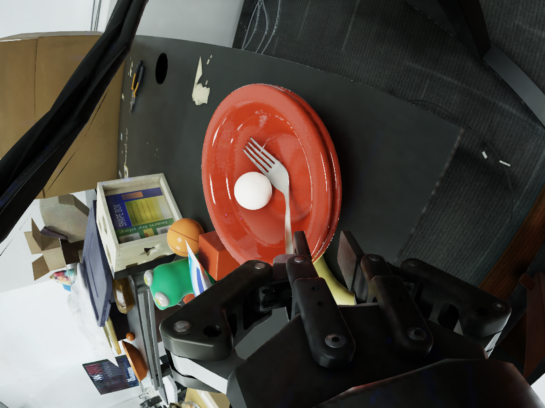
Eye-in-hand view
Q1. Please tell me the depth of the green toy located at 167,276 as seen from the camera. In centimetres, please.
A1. 39.2

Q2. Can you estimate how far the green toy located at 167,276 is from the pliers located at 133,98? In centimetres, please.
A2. 47.5

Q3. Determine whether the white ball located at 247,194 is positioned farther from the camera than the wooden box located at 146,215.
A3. No

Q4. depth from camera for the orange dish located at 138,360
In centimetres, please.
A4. 83.7

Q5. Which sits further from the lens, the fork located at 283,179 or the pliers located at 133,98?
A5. pliers

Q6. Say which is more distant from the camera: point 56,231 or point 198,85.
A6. point 56,231

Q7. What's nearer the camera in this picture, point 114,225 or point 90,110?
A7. point 90,110

